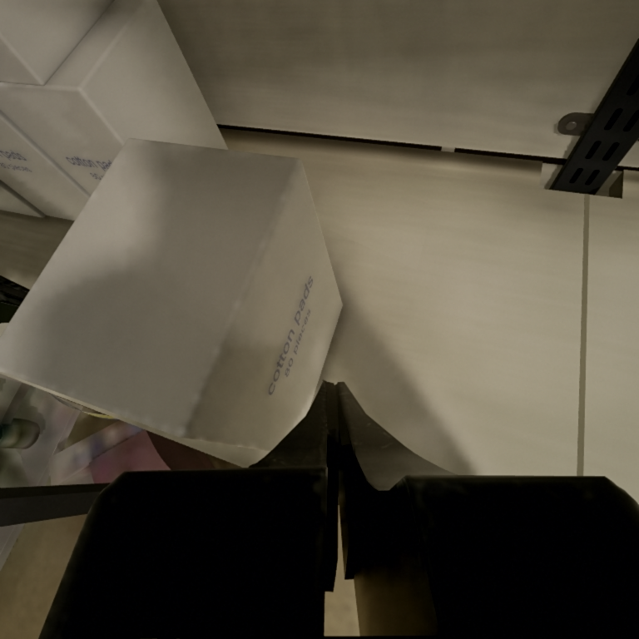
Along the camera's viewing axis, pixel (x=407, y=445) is 9.1 inches out.
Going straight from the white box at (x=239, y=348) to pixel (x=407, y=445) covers 5.9 inches.
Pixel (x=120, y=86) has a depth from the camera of 8.5 inches.
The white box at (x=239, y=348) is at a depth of 5.2 inches.
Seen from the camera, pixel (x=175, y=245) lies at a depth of 5.5 inches.
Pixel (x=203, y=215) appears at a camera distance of 5.6 inches.
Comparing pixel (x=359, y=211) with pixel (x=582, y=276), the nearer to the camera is pixel (x=582, y=276).
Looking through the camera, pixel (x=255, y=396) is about 6.2 inches away.
